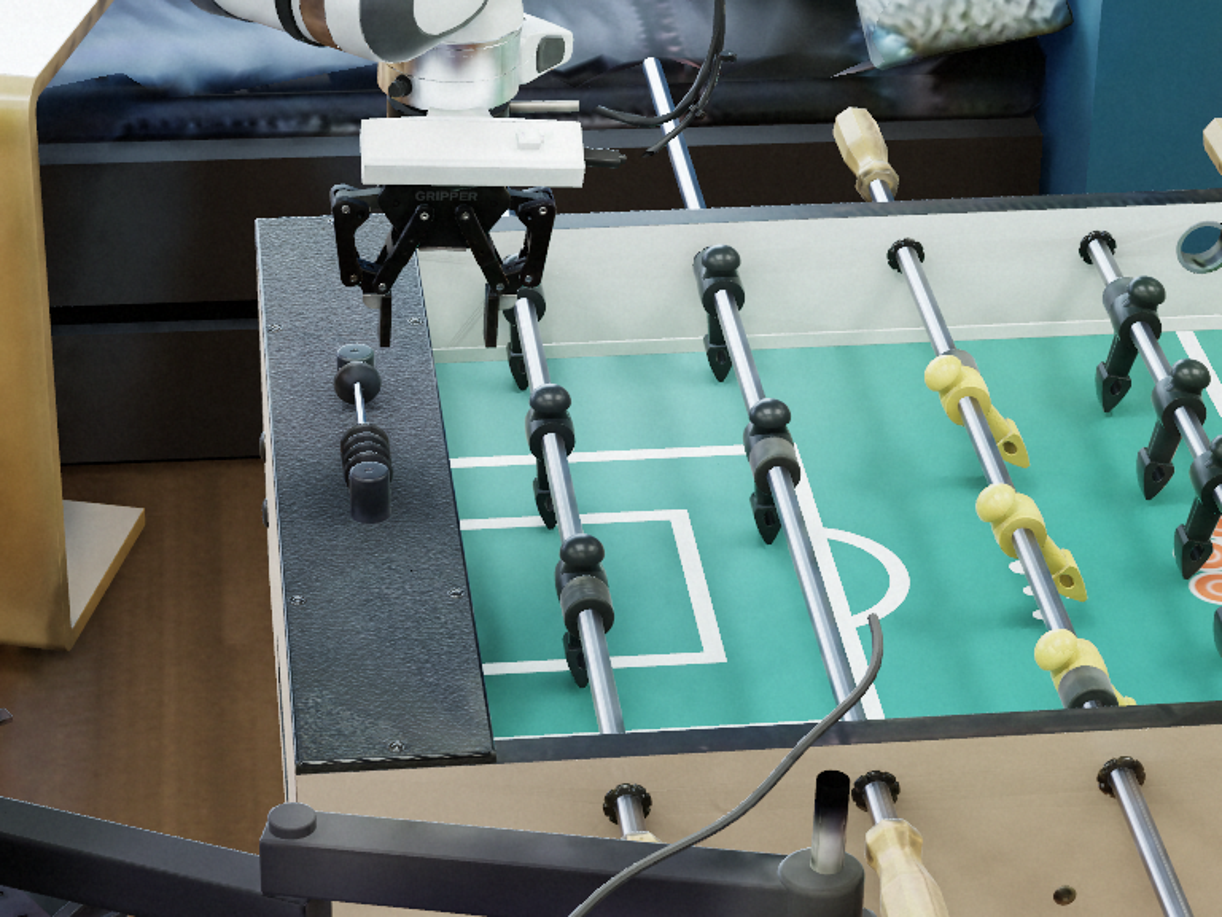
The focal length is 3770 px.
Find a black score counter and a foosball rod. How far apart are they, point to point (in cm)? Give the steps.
Black score counter: at (377, 486), depth ≈ 241.7 cm
Foosball rod: at (560, 511), depth ≈ 251.4 cm
Difference in the image plane ≈ 11.7 cm
Depth difference = 251.4 - 241.7 = 9.7 cm
Straight-line distance = sqrt(difference in the image plane^2 + depth difference^2) = sqrt(11.7^2 + 9.7^2) = 15.2 cm
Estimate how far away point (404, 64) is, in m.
2.285
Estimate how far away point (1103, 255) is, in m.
2.859
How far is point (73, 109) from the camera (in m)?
4.013
